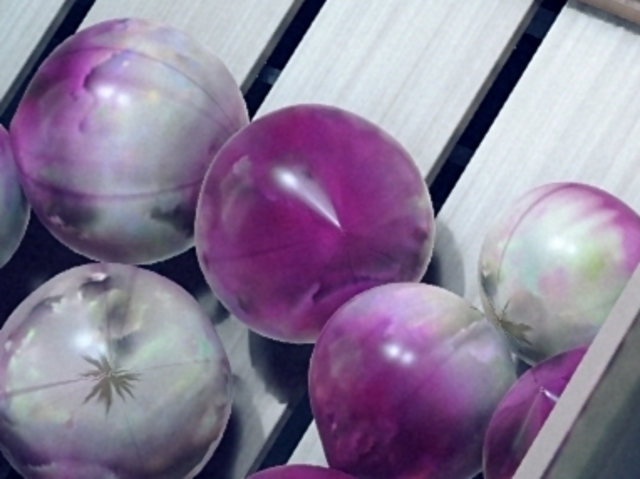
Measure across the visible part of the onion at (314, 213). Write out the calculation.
Actual size: about 6.7 cm
Opposite edges: (206, 277), (412, 156)
Size in pixels = sqrt((412 - 206)^2 + (277 - 156)^2) = 239 px
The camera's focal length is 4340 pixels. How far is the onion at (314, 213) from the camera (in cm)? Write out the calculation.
Depth = focal length * actual size / size in pixels = 4340 * 6.7 / 239 = 121.7 cm
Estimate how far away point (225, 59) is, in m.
1.316
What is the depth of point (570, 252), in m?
1.182
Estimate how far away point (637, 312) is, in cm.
108.3
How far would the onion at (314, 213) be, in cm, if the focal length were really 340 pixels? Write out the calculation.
Depth = focal length * actual size / size in pixels = 340 * 6.7 / 239 = 9.5 cm
